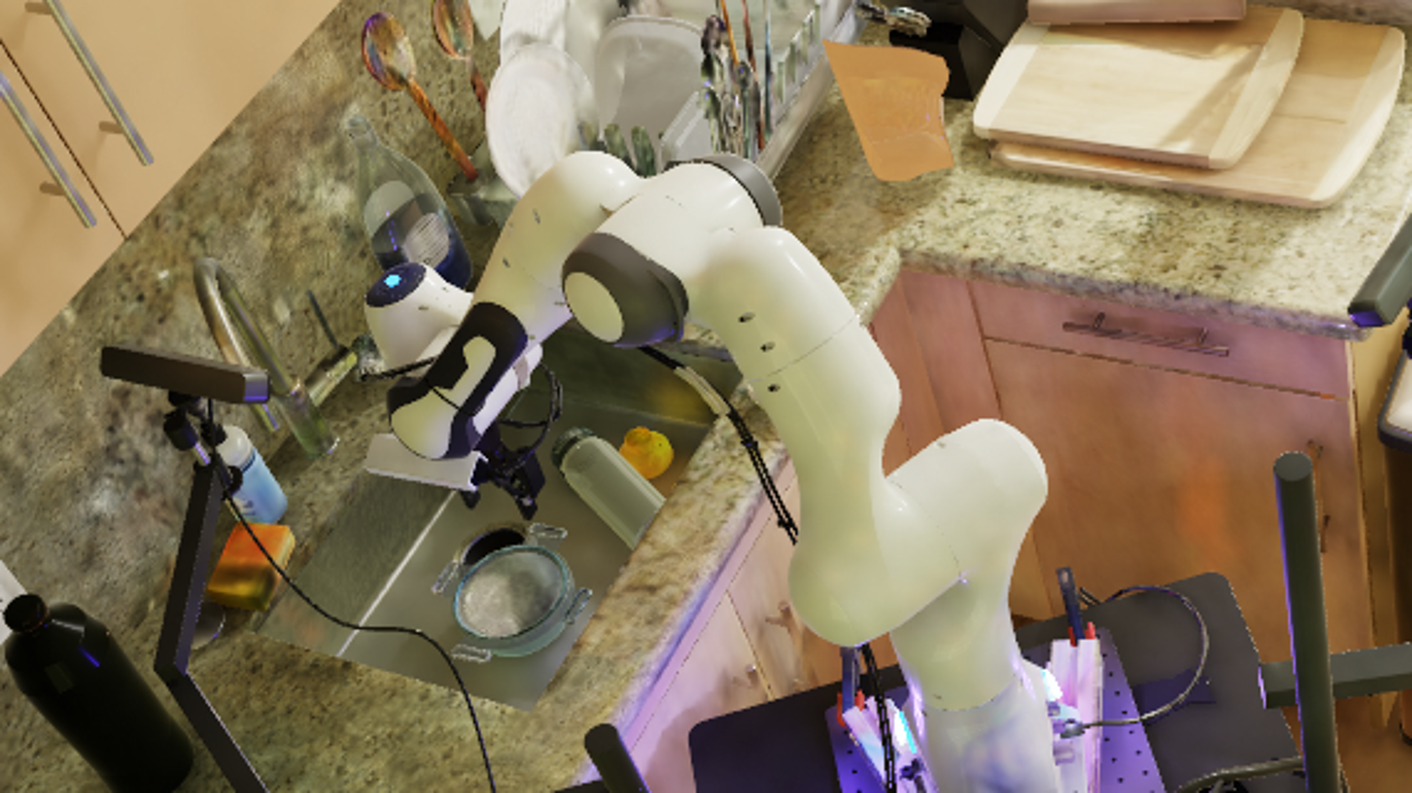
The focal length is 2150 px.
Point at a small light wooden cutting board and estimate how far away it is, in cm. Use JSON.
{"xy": [1217, 65], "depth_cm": 260.3}
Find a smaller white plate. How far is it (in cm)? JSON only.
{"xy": [521, 135], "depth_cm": 261.3}
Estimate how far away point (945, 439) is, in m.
1.875
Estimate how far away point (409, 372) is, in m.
2.123
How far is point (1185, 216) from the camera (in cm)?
248.6
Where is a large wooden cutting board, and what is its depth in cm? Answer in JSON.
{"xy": [1294, 157], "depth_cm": 249.0}
